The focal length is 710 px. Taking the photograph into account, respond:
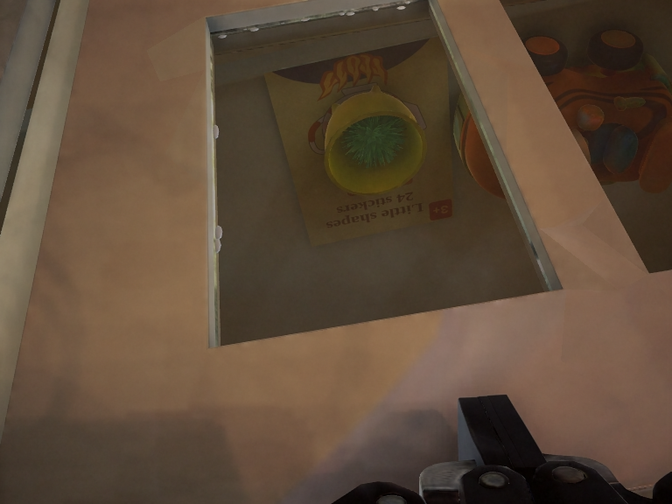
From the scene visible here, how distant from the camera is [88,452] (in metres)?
0.19

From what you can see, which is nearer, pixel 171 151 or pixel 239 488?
pixel 239 488

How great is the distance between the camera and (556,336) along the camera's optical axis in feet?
0.65

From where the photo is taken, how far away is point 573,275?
0.21 metres

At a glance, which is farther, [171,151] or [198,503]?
[171,151]

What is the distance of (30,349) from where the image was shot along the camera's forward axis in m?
0.21

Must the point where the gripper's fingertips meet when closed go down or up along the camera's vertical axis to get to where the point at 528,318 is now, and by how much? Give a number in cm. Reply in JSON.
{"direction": "up", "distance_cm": 2.4}

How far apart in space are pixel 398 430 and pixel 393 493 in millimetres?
68

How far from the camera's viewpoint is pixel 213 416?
19.3cm

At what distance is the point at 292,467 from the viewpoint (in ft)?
0.59

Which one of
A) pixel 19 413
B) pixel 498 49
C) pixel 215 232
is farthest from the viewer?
pixel 498 49

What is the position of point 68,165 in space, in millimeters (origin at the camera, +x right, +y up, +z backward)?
(-102, 33, -270)

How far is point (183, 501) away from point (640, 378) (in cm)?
12.2

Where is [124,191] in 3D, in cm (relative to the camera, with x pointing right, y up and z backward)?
(-7.6, 2.2, -25.7)

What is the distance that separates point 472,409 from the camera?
0.513 feet

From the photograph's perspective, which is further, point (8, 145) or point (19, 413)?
point (8, 145)

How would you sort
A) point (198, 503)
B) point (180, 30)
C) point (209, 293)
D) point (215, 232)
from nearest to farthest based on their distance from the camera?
1. point (198, 503)
2. point (209, 293)
3. point (215, 232)
4. point (180, 30)

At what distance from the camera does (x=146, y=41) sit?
0.32m

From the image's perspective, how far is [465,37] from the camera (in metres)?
0.30

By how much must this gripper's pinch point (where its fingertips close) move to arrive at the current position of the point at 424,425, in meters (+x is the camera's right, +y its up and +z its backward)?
(-0.011, -0.002, -0.018)

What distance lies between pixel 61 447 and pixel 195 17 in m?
0.21

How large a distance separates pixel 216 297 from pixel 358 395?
0.07 meters

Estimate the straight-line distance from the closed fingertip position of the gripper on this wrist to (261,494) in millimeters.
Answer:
57

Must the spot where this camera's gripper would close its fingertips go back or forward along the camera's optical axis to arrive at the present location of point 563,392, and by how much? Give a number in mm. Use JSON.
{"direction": "forward", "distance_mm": 20}

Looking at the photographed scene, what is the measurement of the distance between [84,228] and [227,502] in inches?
4.57

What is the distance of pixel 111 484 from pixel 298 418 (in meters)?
0.05

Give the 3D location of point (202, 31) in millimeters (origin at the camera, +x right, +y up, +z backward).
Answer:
(-61, 100, -323)
